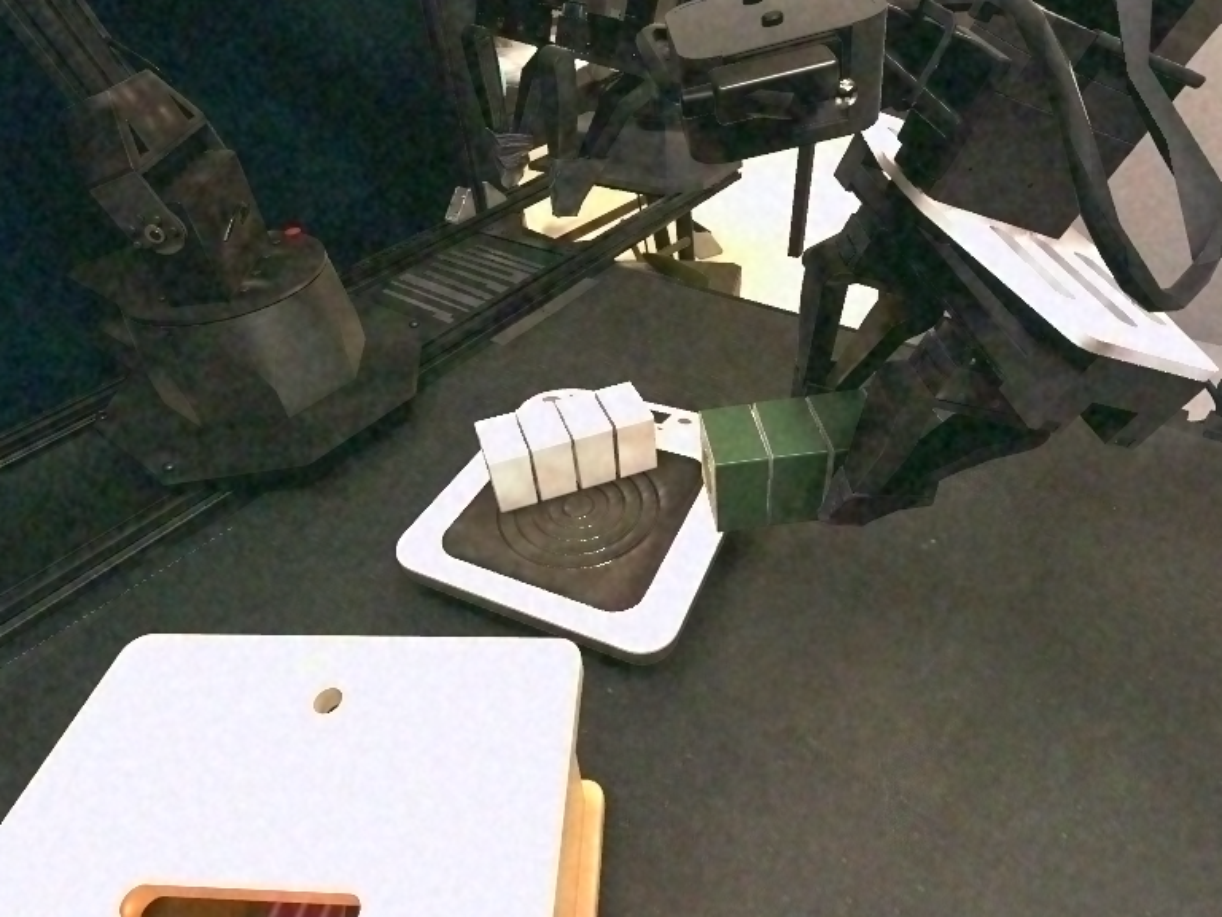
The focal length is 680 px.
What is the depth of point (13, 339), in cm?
52.2
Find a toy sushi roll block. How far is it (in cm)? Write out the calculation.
Pixel: (632, 443)
Edges: (618, 385), (642, 471)
Size in the image = sqrt((642 - 618)^2 + (471 - 385)^2) = 89 px
True size ≈ 4.9 cm
Distance = focal length * true size / size in the image = 680 * 4.9 / 89 = 37.4 cm
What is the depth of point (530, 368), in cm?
52.5
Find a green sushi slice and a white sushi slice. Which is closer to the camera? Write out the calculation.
Green sushi slice: at (797, 425), depth ≈ 26.2 cm
White sushi slice: at (576, 411), depth ≈ 35.9 cm
Comparison: 26.2 < 35.9
Closer: green sushi slice
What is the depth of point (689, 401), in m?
0.478
